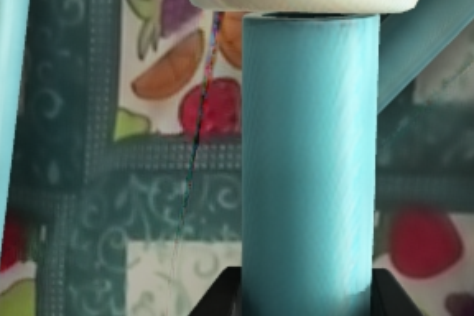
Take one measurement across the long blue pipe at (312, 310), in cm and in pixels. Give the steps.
Physical size ≈ 2.0 cm
Edge pixels: (242, 310), (370, 310)
Apparent size = 370 - 242 = 128 px
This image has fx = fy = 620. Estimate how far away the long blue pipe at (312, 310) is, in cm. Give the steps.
Depth = focal length × physical size / apparent size = 620 × 2.0 / 128 = 9.7 cm
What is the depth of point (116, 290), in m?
0.247
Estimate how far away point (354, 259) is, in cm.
9.2
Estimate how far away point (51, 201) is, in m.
0.247
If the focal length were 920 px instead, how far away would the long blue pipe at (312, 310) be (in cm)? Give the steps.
Depth = focal length × physical size / apparent size = 920 × 2.0 / 128 = 14.4 cm
